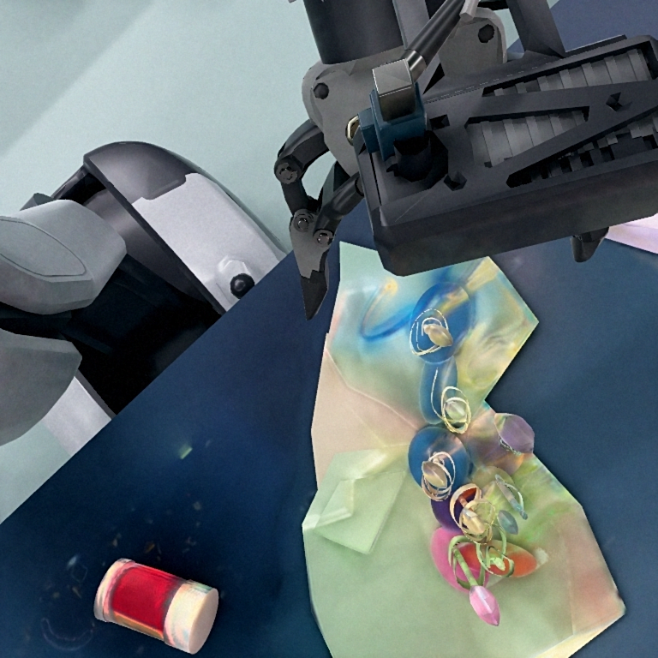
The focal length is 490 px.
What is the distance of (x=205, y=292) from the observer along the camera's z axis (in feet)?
3.058

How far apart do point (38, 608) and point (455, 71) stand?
57.8 cm

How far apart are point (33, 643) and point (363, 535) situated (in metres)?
0.348

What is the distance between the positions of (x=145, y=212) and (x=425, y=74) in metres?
0.957

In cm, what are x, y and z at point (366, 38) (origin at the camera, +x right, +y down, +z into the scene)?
(1.2, -9.7, 16.3)

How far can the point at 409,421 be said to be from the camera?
16.42 inches

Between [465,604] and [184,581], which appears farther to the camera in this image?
[184,581]

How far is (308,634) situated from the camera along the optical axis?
0.419 m

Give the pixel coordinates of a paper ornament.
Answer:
[482, 597]

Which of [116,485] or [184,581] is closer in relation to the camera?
[184,581]

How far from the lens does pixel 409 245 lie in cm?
10.8

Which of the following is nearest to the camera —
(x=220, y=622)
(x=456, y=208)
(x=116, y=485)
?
(x=456, y=208)

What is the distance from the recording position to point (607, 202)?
0.340 ft

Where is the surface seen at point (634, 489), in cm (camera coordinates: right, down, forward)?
(23.7, 12.5, 38.0)

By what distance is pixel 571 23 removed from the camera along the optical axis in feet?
1.436

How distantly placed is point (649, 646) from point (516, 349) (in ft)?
0.782

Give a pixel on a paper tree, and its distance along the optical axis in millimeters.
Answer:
(436, 451), 407 millimeters

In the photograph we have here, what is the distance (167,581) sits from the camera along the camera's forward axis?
0.420 m

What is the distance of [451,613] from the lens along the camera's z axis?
1.285 feet
